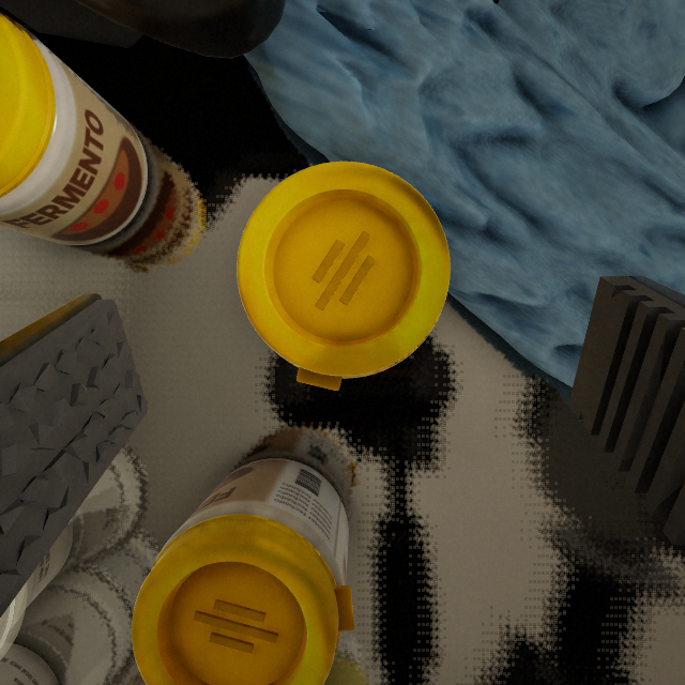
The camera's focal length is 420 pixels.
**What is the depth value of the jar @ [63, 200], in mm?**
131 millimetres.

**Any idea how far the spot at [88, 529] is from the jar @ [63, 200], in mm?**
128 millimetres.

**Which has the larger distance to the camera, the spot at [351, 245] or the spot at [482, 458]?**
The spot at [482, 458].

**Looking at this photo, what's the depth of the spot at [425, 206], in mm?**
102 millimetres.

**Which is closer to where the photo was taken from, the spot at [421, 239] or the spot at [88, 529]?**
The spot at [421, 239].

**distance camera the spot at [191, 537]
I need it in mm.**
110 millimetres.

**300 millimetres: is the spot at [360, 518] farther than that from the camera?**
No.

